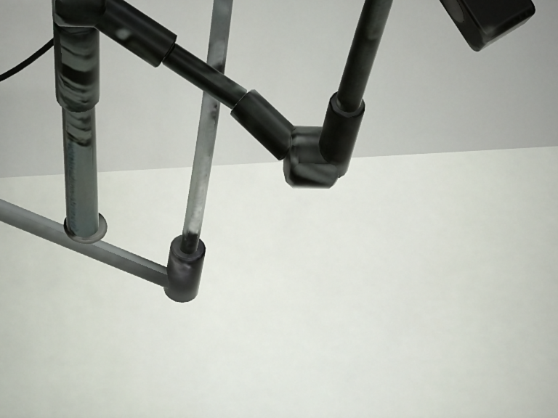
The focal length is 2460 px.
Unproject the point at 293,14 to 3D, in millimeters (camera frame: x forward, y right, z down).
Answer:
(2918, 18, -231)

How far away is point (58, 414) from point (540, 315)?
0.545 metres

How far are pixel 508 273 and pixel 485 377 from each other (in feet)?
0.485

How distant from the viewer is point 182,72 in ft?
5.110

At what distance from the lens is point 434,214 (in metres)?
2.751

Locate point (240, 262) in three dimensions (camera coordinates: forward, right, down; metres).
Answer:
(2.673, -0.042, 0.058)

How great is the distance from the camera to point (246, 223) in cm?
270.8

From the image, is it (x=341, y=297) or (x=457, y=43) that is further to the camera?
(x=457, y=43)

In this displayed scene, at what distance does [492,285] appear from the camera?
2698 millimetres

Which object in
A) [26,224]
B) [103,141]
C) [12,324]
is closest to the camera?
[26,224]

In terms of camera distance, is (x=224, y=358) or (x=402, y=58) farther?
(x=402, y=58)

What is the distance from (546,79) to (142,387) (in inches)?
26.33

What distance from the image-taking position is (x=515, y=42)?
9.633 feet

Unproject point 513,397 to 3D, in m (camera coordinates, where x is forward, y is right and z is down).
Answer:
(2.606, 0.248, 0.200)

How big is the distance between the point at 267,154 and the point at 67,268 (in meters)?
0.285

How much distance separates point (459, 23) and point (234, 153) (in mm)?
1449

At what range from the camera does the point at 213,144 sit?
5.918 ft

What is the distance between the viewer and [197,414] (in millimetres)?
2540

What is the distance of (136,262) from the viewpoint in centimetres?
188.7

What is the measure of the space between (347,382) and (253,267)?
0.575 ft

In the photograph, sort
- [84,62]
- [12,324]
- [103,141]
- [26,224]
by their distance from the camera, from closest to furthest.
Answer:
1. [84,62]
2. [26,224]
3. [12,324]
4. [103,141]

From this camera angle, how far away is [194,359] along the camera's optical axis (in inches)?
101.71
